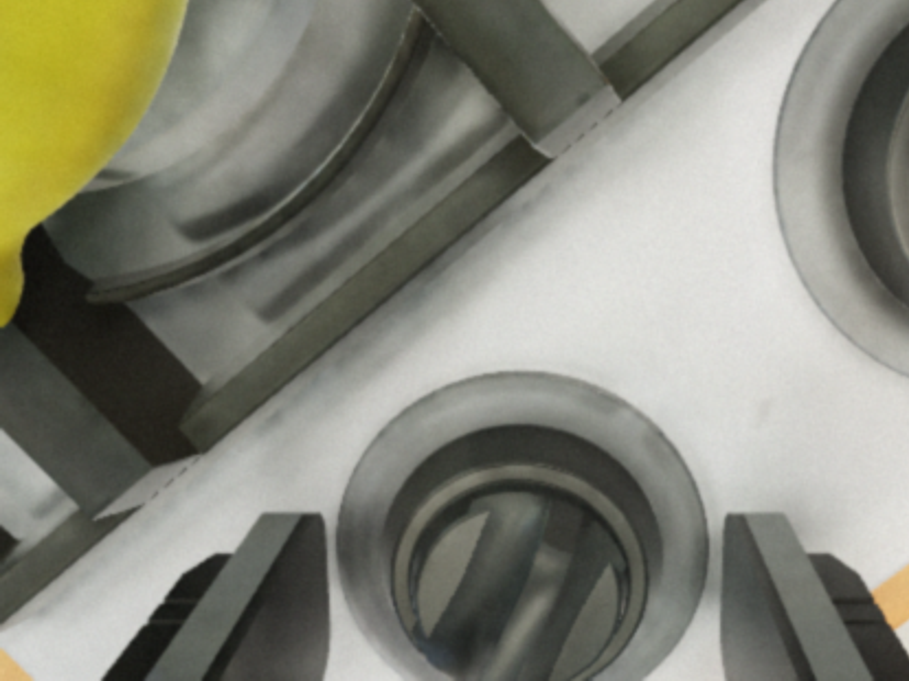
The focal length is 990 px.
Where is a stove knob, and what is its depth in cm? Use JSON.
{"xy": [510, 552], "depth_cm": 11.5}
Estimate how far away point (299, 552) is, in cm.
11.2
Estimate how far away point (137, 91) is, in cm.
8.6
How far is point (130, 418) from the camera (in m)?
0.111
